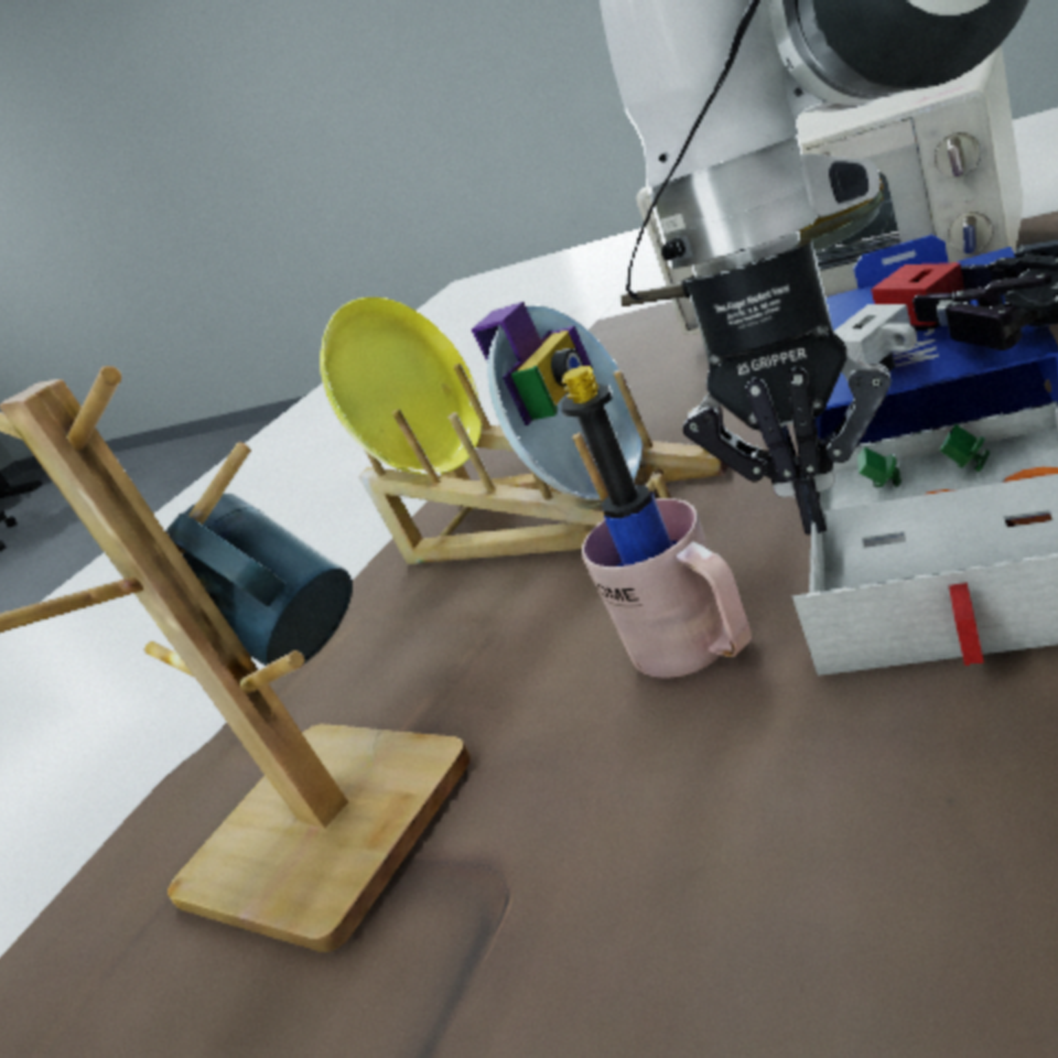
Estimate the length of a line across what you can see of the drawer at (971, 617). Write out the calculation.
Physical size ~ 5.3 cm
Edge pixels: (968, 566), (975, 663)
Size in pixels = sqrt((975 - 968)**2 + (663 - 566)**2) = 97 px
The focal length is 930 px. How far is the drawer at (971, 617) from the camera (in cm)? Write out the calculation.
Depth = focal length * physical size / size in pixels = 930 * 5.3 / 97 = 50.8 cm
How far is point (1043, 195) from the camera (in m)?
1.160
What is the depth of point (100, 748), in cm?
85.4
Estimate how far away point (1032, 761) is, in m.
0.473
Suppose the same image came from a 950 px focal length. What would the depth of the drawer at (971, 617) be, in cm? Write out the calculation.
Depth = focal length * physical size / size in pixels = 950 * 5.3 / 97 = 51.9 cm
